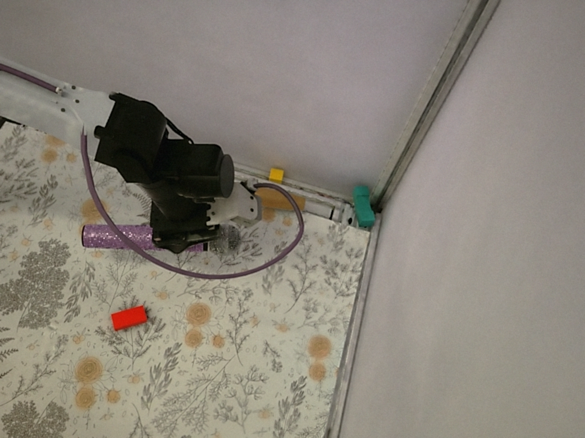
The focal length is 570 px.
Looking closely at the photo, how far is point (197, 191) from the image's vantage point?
0.70 metres

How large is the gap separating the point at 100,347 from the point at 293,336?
0.30 m

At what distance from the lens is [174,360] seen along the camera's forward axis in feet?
2.87

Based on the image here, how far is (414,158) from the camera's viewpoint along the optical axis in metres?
0.93

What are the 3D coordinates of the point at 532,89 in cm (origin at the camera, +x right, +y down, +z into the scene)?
(20.3, -10.9, 47.8)

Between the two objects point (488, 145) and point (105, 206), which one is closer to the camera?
point (488, 145)

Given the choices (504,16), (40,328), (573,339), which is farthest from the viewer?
(40,328)

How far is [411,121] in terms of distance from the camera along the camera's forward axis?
87.3 centimetres

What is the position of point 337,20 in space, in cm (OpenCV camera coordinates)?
(6.3, -27.6, 78.5)

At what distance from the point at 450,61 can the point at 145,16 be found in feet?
1.51

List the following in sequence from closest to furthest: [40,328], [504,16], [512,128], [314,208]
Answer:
[512,128] < [504,16] < [40,328] < [314,208]

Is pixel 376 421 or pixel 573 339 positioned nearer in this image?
pixel 573 339

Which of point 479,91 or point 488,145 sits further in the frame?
point 479,91

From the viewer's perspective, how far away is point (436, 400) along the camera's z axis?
488 mm

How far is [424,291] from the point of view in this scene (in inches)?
24.86

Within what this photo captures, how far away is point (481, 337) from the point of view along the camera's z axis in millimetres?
429

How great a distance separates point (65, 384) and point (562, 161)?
29.27 inches

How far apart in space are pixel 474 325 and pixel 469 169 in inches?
8.04

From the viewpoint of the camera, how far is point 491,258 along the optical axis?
457 mm

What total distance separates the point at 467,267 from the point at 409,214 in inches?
13.18

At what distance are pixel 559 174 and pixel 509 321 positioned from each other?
10.5cm

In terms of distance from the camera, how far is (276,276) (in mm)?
968

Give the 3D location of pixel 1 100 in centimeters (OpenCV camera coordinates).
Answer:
(-31.3, -12.8, 60.9)
